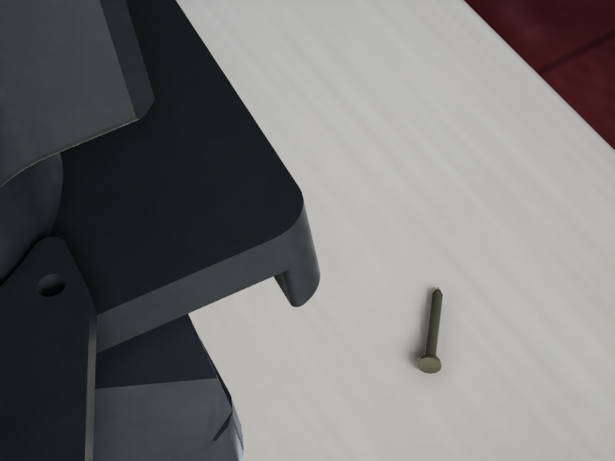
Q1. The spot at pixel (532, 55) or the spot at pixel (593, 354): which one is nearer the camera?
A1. spot at pixel (593, 354)

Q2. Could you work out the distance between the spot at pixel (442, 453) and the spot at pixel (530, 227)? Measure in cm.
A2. 7.1

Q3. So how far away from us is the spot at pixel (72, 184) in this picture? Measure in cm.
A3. 21.2

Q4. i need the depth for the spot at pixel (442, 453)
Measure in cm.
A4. 40.9

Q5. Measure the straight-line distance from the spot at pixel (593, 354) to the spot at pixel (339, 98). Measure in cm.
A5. 11.3

